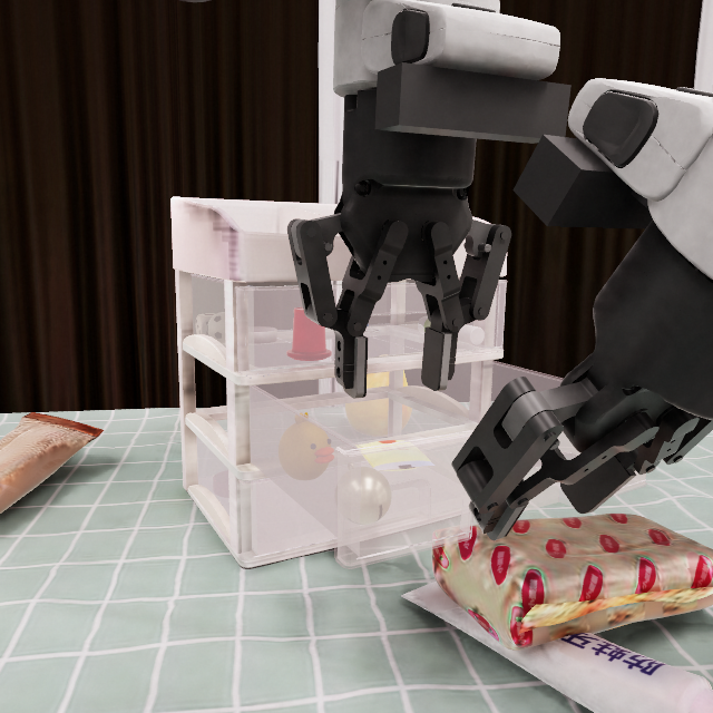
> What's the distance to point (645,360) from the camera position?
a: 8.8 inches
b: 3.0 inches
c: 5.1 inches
a
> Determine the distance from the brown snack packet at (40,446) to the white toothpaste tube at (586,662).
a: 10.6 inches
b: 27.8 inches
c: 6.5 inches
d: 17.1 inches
d
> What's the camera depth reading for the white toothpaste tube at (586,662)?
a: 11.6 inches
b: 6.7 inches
a
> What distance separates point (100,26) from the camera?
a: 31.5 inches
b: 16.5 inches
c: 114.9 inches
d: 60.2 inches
a
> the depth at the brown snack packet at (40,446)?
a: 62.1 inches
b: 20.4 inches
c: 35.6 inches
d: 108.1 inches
b
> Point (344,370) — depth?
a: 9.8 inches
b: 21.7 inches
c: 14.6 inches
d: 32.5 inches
c
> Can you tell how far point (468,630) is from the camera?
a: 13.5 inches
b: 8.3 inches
a
